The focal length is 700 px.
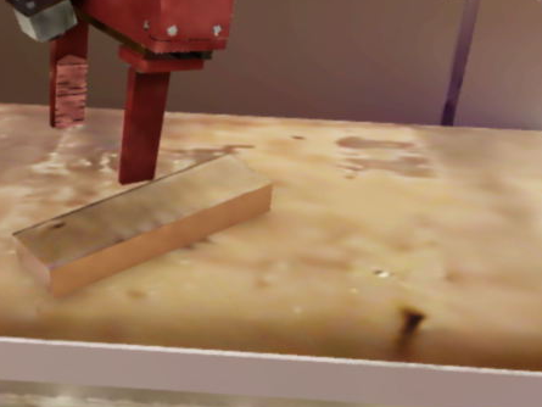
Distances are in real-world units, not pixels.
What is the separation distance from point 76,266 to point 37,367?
0.268 ft

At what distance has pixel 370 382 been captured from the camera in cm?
36.6

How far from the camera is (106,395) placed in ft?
1.217

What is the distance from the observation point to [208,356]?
14.23 inches

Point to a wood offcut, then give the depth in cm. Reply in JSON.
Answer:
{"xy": [190, 190], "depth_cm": 50.5}

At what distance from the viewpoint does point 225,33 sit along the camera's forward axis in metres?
0.359

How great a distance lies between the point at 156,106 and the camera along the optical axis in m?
0.391

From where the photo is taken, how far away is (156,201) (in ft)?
1.612

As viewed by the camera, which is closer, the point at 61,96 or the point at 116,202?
the point at 61,96

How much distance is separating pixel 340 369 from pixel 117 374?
119 millimetres

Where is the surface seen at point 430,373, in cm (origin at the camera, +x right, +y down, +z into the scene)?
(8.2, 8.7, 36.1)

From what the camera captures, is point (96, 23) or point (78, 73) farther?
point (78, 73)

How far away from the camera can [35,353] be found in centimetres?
36.5

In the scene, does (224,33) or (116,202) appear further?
(116,202)

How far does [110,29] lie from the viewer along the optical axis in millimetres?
371

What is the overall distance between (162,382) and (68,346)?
0.174ft

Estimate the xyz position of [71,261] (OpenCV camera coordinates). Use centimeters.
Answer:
(-12.4, 3.6, 43.3)

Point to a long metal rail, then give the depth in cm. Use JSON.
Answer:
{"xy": [258, 386], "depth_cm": 37.2}

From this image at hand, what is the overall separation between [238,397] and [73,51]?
23.6 centimetres
